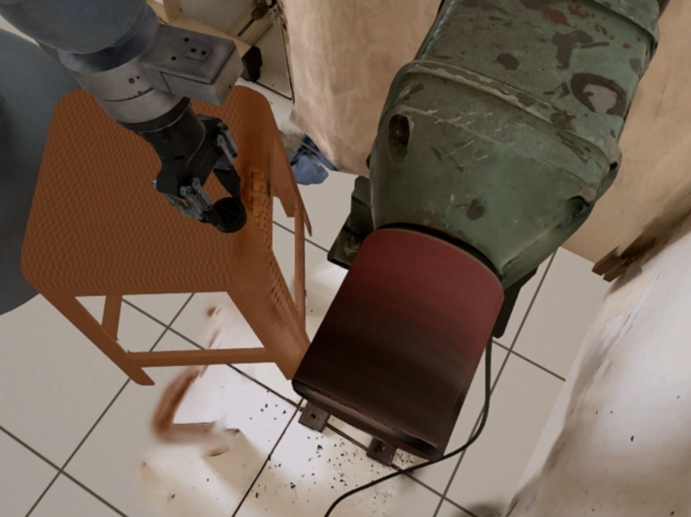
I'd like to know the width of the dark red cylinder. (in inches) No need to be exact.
3
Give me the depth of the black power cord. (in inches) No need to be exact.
32
